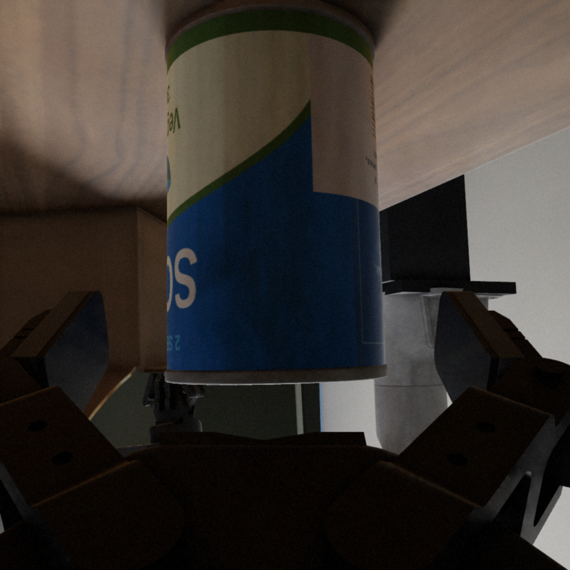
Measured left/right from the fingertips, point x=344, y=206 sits 0.02 m to the right.
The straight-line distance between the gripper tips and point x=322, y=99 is 0.06 m.
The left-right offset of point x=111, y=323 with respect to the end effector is 0.11 m to the left.
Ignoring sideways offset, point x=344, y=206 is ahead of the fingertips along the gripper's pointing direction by 0.01 m.
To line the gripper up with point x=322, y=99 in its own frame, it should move 0.01 m to the right and 0.05 m up.
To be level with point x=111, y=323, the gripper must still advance 0.19 m.
